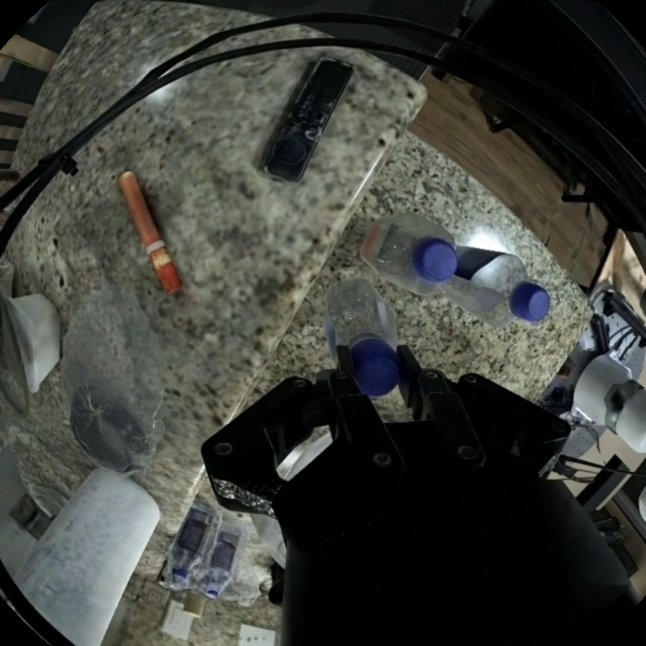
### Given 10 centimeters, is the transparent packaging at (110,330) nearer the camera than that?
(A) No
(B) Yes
A

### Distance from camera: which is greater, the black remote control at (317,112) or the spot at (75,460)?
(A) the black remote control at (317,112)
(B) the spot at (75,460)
B

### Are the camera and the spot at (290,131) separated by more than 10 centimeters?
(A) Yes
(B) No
A

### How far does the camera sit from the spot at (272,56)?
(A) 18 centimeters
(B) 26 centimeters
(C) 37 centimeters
A

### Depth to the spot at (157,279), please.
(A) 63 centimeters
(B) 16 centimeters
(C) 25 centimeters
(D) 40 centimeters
C

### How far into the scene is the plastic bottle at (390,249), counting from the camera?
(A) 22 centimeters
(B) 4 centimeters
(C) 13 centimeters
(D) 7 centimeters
A

